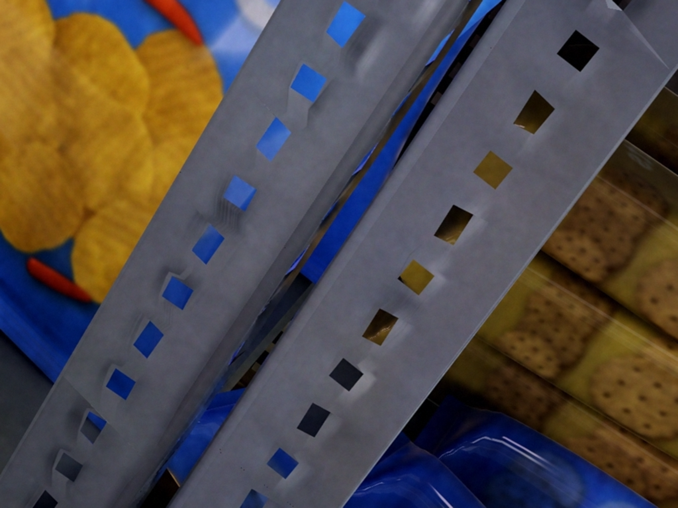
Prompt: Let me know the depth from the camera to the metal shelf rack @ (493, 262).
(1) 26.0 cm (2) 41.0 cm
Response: 2

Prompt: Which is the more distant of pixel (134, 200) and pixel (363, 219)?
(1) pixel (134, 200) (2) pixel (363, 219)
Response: 1

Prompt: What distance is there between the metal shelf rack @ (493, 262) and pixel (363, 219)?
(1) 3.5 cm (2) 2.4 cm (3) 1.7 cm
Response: 1

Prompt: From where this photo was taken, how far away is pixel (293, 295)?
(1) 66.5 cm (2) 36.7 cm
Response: 1

